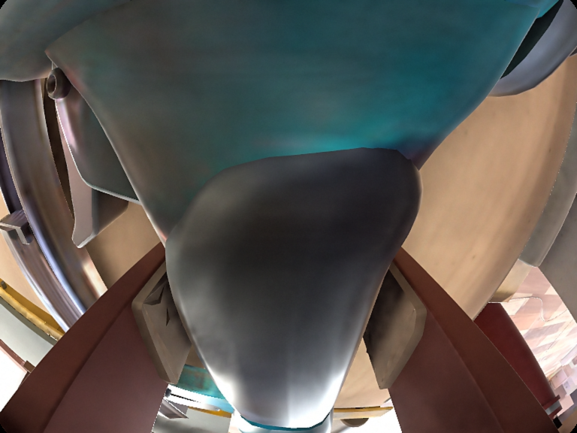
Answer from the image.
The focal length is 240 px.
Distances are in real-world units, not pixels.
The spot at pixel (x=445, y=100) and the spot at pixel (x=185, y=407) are 21.8cm apart.
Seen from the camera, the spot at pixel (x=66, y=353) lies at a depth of 1.8cm.
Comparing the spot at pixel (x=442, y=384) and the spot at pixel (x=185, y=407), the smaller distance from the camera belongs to the spot at pixel (x=442, y=384).
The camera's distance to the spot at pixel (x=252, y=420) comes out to 6.0cm.
